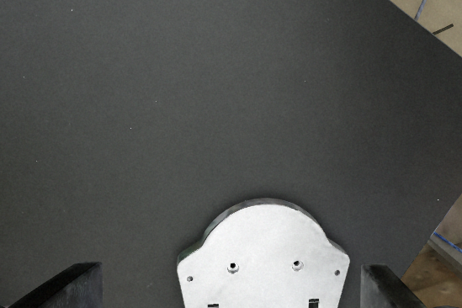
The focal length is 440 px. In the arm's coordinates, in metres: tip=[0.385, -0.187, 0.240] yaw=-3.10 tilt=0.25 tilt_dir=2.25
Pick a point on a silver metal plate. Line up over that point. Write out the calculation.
Silver metal plate: pixel (233, 261)
Spot straight below the gripper: (210, 115)
Gap right in the image ~ 0.021 m
Gap up in the image ~ -0.154 m
Image right, in the arm's axes = (cos(yaw), sin(yaw)) = (cos(-3.10), sin(-3.10)) = (-0.999, -0.042)
Image up, in the arm's axes = (-sin(yaw), cos(yaw)) = (0.042, -0.999)
Move = gap right * image right + gap up * image up = 0.021 * (-0.999, -0.042) + (-0.154) * (0.042, -0.999) = (-0.027, 0.153) m
New position = tip + move = (0.385, -0.187) + (-0.027, 0.153) = (0.358, -0.034) m
Distance to move = sqrt((-0.027)**2 + 0.153**2) = 0.155 m
Already lined up (within 0.02 m)? 0.155 >= 0.02, so no
